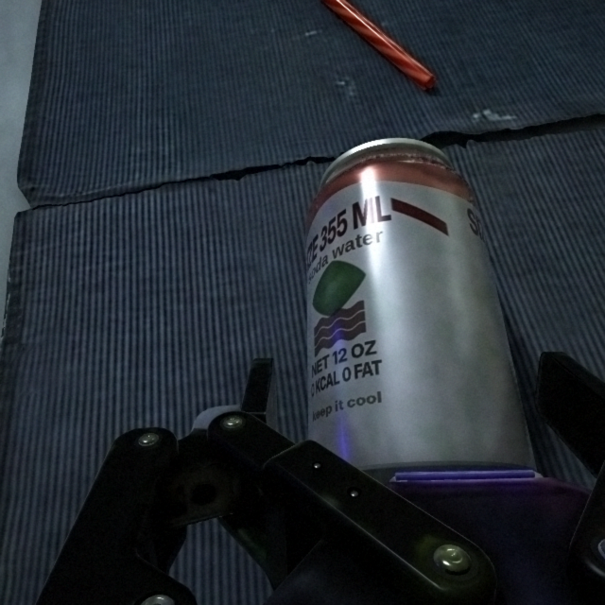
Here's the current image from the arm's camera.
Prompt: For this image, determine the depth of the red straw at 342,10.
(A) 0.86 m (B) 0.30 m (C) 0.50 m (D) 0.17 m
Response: B

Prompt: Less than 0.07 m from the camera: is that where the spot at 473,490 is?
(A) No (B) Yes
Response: A

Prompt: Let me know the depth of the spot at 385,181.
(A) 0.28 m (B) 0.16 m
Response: B

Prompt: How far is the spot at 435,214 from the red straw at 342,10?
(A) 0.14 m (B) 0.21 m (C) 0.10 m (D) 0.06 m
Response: B

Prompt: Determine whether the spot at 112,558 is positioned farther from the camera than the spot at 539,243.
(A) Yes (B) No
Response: B

